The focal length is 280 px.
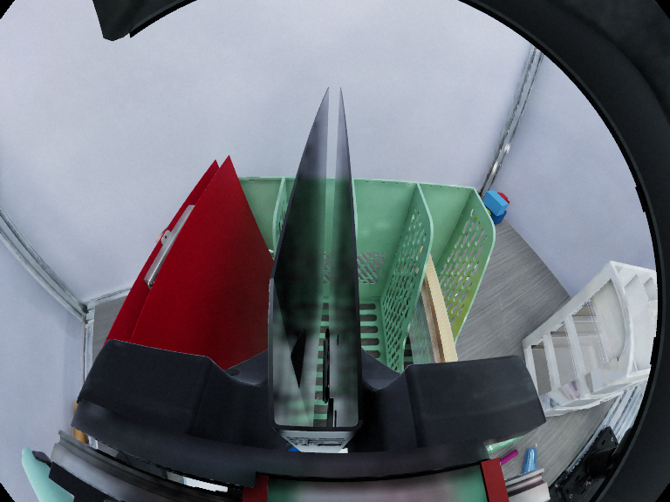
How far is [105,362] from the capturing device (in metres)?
0.03

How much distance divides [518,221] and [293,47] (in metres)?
0.76

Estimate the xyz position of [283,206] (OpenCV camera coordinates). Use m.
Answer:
(-0.060, -0.052, 0.326)

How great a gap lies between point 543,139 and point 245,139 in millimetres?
716

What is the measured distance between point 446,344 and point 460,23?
55.9 centimetres

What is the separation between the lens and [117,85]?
261 millimetres

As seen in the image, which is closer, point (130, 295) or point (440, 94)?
point (130, 295)

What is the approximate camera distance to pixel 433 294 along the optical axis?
0.963 ft

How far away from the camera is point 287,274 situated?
0.281 feet

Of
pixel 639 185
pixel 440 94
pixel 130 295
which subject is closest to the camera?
pixel 639 185

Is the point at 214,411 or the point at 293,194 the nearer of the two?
the point at 214,411

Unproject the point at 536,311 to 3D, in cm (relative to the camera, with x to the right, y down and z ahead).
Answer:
(46.0, 13.9, 51.8)

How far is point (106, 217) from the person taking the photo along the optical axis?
0.39 meters

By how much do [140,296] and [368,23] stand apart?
18.74 inches

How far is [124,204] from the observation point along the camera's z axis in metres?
0.40

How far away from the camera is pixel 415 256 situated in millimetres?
327

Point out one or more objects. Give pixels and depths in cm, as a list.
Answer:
- green file organizer rack (383,205): 35.2 cm

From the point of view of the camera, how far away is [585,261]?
20.64 inches
